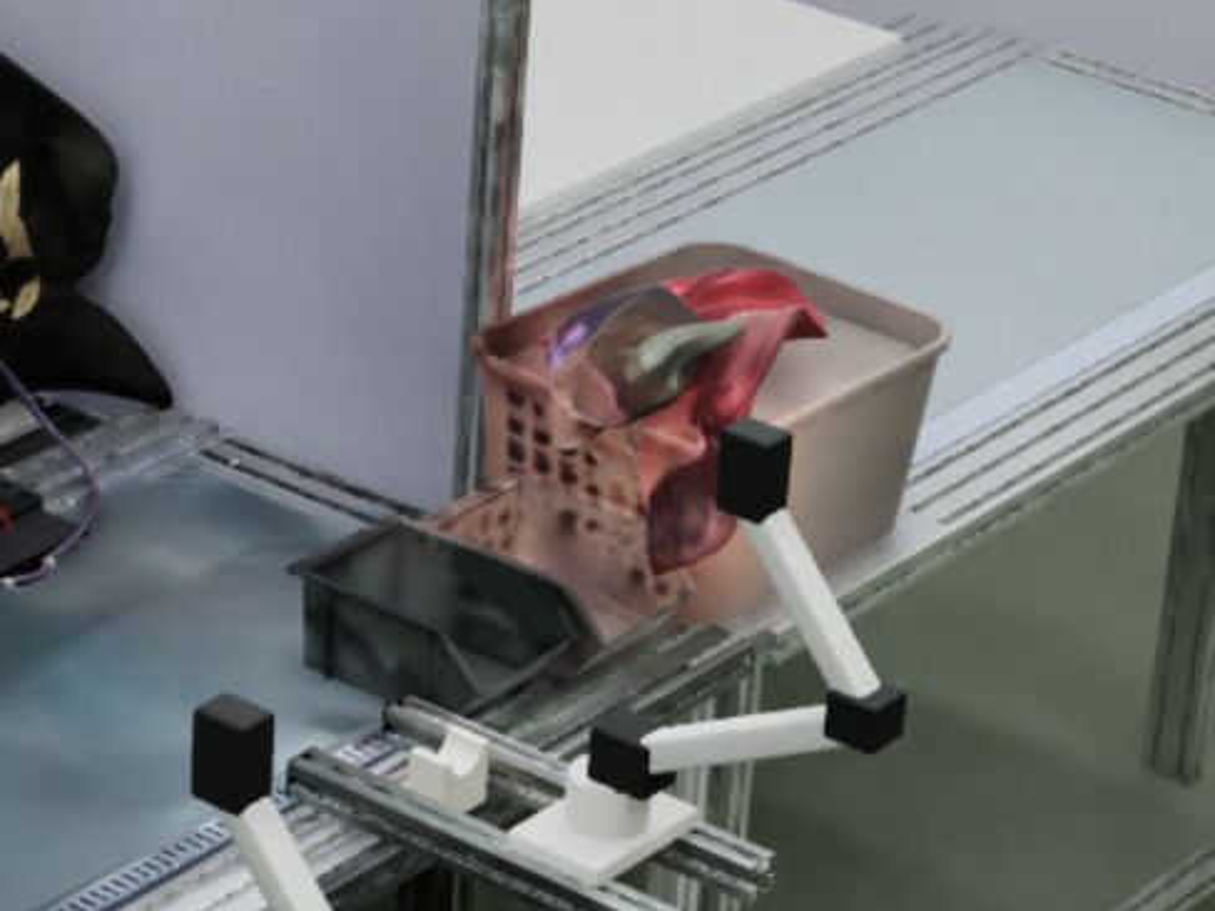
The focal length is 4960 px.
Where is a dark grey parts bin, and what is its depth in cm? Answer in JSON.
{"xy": [397, 578], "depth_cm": 378.0}
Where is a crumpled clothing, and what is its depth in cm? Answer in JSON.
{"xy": [593, 377], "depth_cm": 374.3}
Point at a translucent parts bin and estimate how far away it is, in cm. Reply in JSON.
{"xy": [606, 573], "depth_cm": 380.9}
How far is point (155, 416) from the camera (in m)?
4.101
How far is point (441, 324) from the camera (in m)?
3.901
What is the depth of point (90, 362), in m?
4.075
